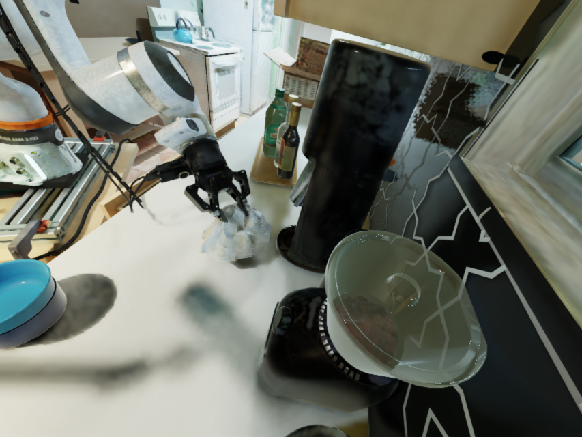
**Question:** How far does the camera sit from the dark vinegar bottle @ (285,171)? I need it in mm. Reply in plain English.
**Answer:** About 760 millimetres.

**Question:** Tell me how far into the scene the tall black machine @ (354,113) sits, measured from the camera. I need it in mm. Reply in plain English.
**Answer:** I'd estimate 290 millimetres.

**Question:** What's the camera depth reading for the spot at pixel (117,292)? I need it in mm. Reply in plain English.
**Answer:** I'd say 426 millimetres.

**Question:** Between the spot at pixel (461,185) and the light blue bowl @ (32,285), which is nearer the lens? Reply in plain English.
**Answer:** It looks like the spot at pixel (461,185) is nearer.

**Question:** what's the real distance the light blue bowl @ (32,285) to the black grinder @ (435,330)
I need it in mm. Reply in plain English.
**Answer:** My estimate is 579 millimetres.

